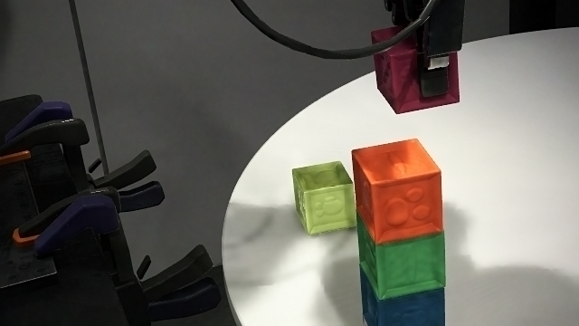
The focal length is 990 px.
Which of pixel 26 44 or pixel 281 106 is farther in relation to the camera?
pixel 281 106

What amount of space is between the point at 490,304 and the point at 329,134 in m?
0.395

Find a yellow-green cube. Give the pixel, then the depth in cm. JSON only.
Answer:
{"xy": [317, 188], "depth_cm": 102.1}

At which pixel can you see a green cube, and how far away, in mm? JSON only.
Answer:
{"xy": [426, 259], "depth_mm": 752}

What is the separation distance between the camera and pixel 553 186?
1.087 meters

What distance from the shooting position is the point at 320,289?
3.145 ft

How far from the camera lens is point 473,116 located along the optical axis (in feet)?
4.116

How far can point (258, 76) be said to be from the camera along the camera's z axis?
6.996 feet

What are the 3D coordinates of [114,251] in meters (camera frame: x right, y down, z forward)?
(-0.165, 0.083, 0.929)

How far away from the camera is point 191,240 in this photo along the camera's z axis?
2.248m

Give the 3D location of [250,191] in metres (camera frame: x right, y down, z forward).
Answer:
(-0.045, 0.033, 1.137)

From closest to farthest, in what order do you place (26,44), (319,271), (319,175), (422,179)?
(422,179)
(319,271)
(319,175)
(26,44)

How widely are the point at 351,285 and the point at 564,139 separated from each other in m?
0.379

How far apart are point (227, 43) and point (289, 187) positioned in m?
0.986

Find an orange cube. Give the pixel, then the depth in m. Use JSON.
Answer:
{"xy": [391, 214], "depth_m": 0.721}

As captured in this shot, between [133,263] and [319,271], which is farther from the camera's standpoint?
[133,263]

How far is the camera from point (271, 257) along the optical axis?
101.4cm

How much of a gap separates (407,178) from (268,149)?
1.736 ft

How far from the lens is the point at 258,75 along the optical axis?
6.993 feet

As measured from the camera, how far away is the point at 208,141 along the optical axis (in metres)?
2.156
